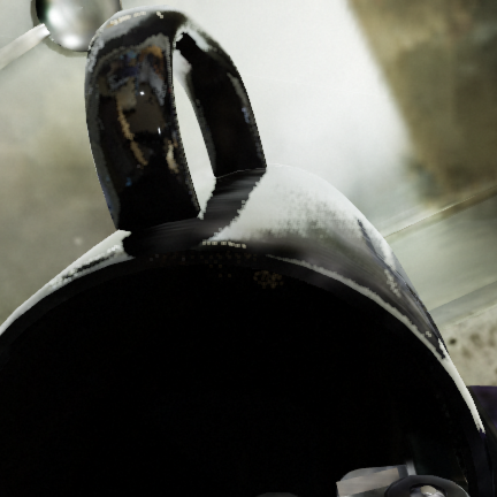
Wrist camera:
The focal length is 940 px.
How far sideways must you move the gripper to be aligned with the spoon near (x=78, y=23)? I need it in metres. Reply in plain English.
Probably 0.126 m left.
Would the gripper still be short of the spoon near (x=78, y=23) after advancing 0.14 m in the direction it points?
yes
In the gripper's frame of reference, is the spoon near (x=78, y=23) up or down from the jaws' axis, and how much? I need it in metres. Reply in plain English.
I'd say 0.068 m up.
